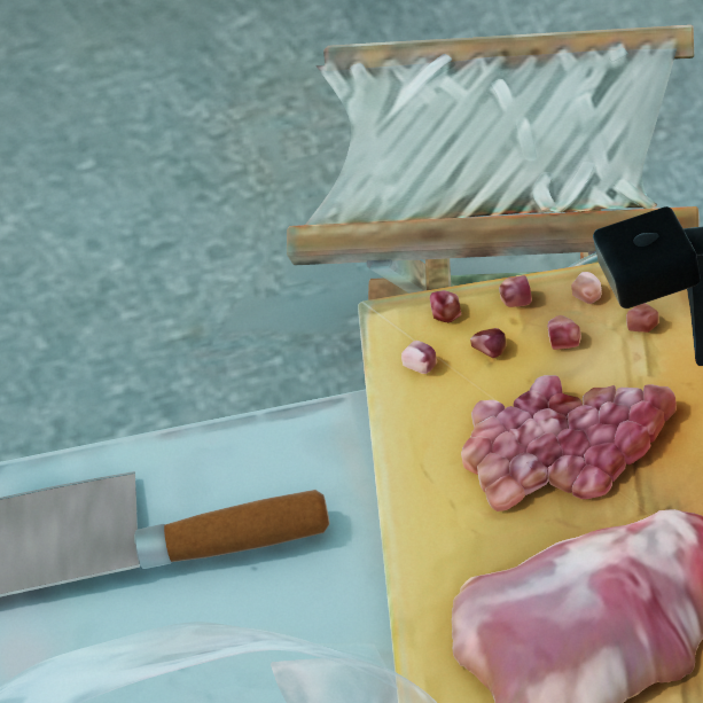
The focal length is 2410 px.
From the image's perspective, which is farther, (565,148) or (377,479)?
(565,148)

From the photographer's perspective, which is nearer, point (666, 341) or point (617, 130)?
point (666, 341)

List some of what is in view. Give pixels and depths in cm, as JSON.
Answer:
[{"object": "steel cleaver", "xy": [18, 555], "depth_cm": 141.6}]

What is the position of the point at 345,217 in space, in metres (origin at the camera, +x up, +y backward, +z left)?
(0.104, -1.872, 0.004)

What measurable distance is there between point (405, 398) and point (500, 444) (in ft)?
0.282

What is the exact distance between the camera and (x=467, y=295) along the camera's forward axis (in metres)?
1.495

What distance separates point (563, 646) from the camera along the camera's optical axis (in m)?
1.240

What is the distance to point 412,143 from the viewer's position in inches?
76.02

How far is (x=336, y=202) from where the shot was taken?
1.892m

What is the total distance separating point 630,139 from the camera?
6.232 feet

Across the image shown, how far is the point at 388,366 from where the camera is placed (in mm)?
1459

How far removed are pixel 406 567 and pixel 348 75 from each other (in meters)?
0.754

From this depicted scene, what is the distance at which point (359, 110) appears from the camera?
1.976 m

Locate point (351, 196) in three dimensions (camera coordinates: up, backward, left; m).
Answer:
(0.121, -1.895, 0.000)

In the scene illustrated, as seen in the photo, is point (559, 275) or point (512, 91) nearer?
point (559, 275)

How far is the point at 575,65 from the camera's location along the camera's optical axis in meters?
1.968

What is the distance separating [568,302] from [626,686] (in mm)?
314

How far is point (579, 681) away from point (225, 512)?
26.2 cm
